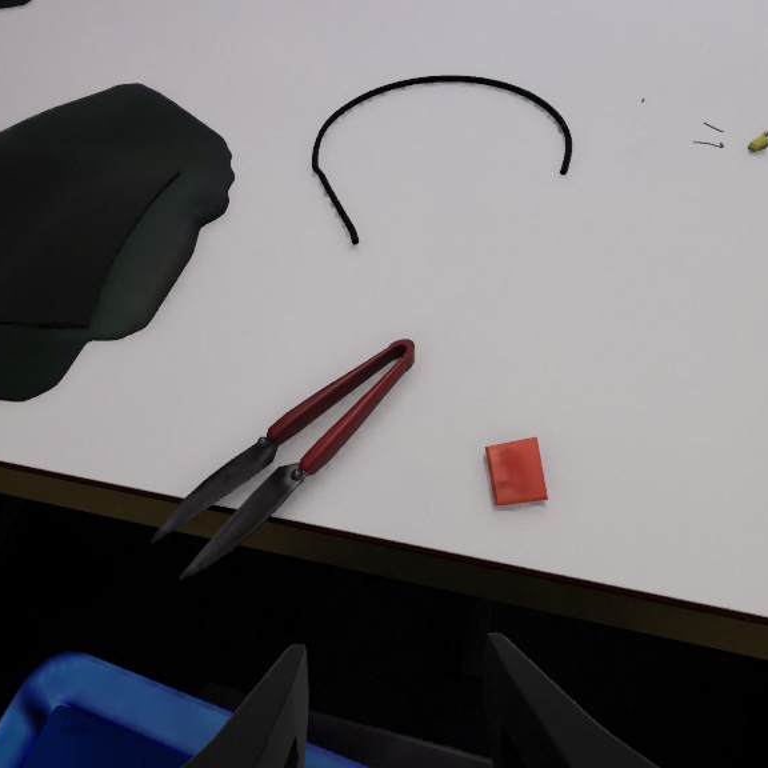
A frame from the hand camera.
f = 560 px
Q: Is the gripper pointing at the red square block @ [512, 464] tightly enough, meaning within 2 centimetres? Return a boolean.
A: False
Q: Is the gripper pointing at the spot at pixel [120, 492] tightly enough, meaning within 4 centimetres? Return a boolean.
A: False
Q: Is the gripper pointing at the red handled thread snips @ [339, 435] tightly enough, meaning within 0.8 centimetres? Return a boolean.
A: False
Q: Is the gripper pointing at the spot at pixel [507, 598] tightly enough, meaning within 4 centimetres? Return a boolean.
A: False
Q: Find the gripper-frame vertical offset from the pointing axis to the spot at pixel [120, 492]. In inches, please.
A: It's 0.5 inches down.
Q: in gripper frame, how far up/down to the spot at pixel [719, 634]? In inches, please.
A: Shift 1.7 inches down.
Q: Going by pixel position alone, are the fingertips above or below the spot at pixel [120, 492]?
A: In the image, the fingertips are below the spot at pixel [120, 492].
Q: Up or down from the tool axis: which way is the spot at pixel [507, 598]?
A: Move down.
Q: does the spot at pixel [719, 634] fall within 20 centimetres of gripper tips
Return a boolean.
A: True
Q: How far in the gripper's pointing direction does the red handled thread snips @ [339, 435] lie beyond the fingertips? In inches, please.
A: 3.6 inches more.
